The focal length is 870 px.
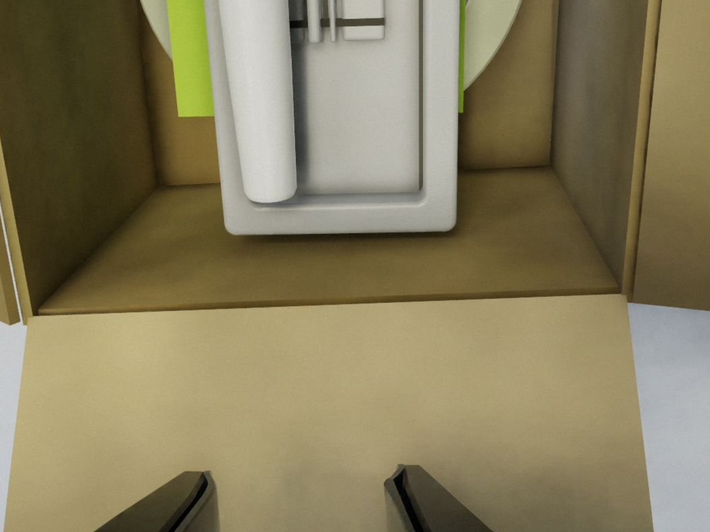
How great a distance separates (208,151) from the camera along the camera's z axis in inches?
11.22

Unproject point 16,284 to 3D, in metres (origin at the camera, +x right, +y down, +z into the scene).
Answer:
(-0.075, 0.004, 0.192)

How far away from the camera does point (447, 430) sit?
0.582 feet

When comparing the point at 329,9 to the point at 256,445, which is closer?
the point at 256,445

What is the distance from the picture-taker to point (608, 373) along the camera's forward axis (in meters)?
0.178

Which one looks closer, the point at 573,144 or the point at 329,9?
the point at 329,9

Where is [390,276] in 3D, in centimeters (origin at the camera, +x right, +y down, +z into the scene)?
(0.8, 0.3, 20.1)

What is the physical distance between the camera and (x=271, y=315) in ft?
0.621

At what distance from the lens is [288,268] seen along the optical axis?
0.690 feet

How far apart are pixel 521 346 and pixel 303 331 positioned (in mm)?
46

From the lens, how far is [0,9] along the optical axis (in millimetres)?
181

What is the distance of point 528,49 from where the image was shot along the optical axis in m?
0.267

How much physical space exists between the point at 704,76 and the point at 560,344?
2.32 inches

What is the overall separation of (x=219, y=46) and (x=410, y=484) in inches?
4.82

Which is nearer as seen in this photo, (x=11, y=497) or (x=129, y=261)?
(x=11, y=497)

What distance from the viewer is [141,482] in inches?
7.09

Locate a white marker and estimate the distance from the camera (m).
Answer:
[267,69], 0.188 m

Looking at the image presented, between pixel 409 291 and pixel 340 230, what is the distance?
0.107ft
